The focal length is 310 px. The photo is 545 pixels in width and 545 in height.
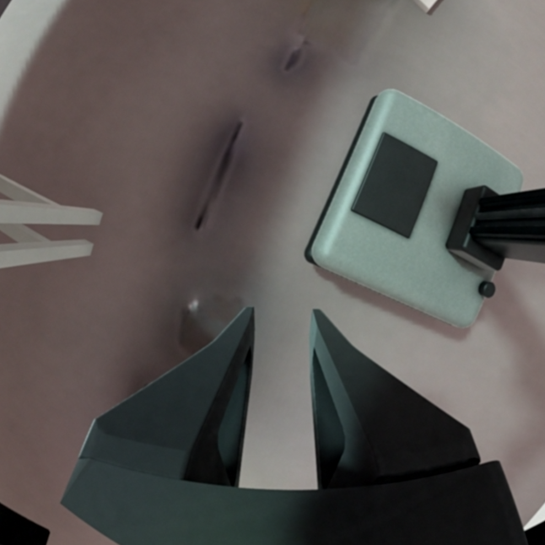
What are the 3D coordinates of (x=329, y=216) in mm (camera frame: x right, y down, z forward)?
(125, -122, 667)

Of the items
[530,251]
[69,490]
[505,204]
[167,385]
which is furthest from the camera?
[505,204]

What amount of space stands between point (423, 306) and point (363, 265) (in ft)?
0.614

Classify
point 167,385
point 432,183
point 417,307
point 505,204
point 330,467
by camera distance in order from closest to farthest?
point 167,385 → point 330,467 → point 505,204 → point 432,183 → point 417,307

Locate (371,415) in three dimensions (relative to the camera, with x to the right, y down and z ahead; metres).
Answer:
(0.017, 0.026, 0.050)

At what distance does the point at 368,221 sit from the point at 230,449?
623 mm

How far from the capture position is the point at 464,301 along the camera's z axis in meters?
0.660

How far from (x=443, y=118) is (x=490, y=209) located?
26.5cm

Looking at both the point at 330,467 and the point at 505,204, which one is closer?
the point at 330,467

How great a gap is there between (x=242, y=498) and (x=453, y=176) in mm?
769

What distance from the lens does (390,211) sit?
0.634 meters

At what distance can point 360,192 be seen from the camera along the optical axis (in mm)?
631

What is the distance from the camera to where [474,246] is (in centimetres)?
55.9

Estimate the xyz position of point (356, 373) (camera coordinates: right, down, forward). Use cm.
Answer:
(1.8, 2.3, 6.5)

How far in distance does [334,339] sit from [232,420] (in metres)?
0.042

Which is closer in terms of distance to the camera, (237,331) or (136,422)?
(136,422)

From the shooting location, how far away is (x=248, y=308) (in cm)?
10.9

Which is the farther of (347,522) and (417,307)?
(417,307)

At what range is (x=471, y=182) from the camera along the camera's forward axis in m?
0.622

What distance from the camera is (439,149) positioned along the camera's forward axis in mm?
616

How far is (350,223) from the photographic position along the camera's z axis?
64.7 cm

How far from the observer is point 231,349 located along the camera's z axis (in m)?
0.077
